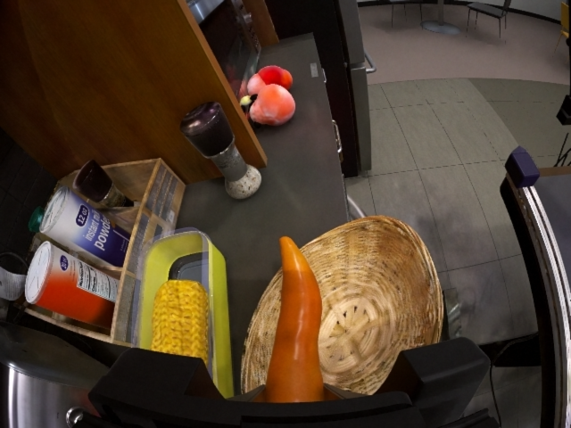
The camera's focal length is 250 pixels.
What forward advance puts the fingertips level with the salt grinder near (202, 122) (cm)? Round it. 18 centimetres
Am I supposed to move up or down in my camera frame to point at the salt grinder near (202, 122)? up
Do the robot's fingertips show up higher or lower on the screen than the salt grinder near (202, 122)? lower
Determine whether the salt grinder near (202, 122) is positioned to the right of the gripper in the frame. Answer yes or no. no
